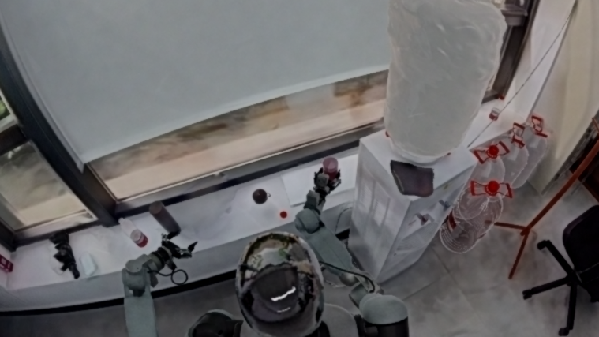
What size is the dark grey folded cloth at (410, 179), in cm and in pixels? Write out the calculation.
Physical span: about 11.7 cm
Edge pixels: (393, 176), (433, 183)
Span in the image = sqrt((433 - 393)^2 + (183 - 176)^2) = 41 px
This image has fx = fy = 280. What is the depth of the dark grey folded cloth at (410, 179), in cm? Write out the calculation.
Depth = focal length * physical span / span in the image = 280 * 11.7 / 41 = 79.9 cm
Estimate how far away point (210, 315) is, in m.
0.542
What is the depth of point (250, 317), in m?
0.307
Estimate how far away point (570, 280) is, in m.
1.058
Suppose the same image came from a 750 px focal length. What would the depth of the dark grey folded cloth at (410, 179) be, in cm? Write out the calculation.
Depth = focal length * physical span / span in the image = 750 * 11.7 / 41 = 214.0 cm
